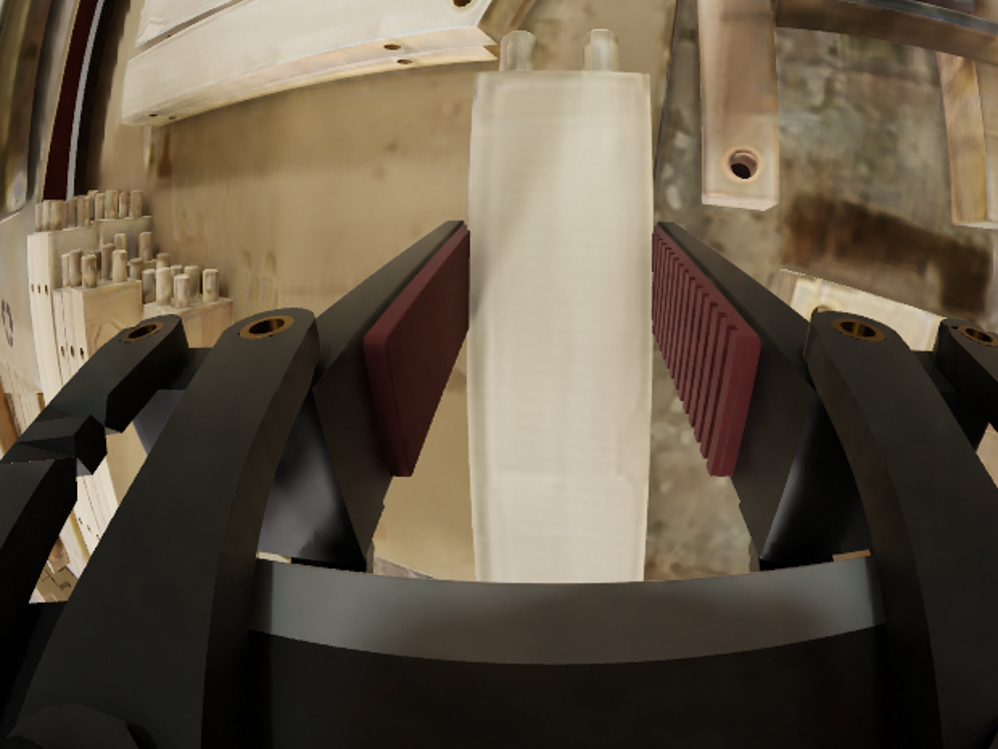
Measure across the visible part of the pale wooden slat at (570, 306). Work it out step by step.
Physical span ≈ 4.1 cm
Edge pixels: (470, 306), (651, 306)
Apparent span = 651 - 470 = 181 px
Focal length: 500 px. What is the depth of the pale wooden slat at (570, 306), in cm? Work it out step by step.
Distance from the camera = focal length · physical span / apparent span = 500 · 4.1 / 181 = 11.3 cm
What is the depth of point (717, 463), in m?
0.07
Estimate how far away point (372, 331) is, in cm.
5.8
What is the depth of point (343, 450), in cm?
5.0
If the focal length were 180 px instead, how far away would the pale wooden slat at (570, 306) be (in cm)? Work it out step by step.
Distance from the camera = focal length · physical span / apparent span = 180 · 4.1 / 181 = 4.1 cm
